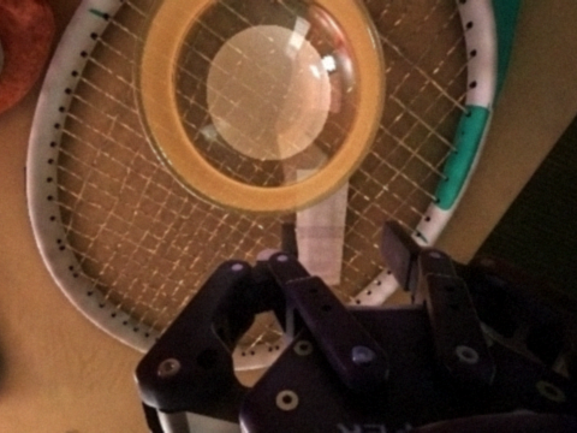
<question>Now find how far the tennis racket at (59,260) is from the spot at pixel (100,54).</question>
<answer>14.9 cm</answer>
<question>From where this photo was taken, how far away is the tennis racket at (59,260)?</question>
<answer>21.8 cm</answer>
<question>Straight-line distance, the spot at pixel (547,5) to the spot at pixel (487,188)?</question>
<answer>11.6 cm</answer>
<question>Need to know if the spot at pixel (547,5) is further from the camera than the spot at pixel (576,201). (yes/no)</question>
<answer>no</answer>
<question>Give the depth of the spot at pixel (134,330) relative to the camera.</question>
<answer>25.3 cm</answer>
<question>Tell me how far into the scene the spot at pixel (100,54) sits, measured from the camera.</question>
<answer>18.3 cm</answer>
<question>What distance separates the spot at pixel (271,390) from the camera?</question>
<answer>7.1 cm</answer>
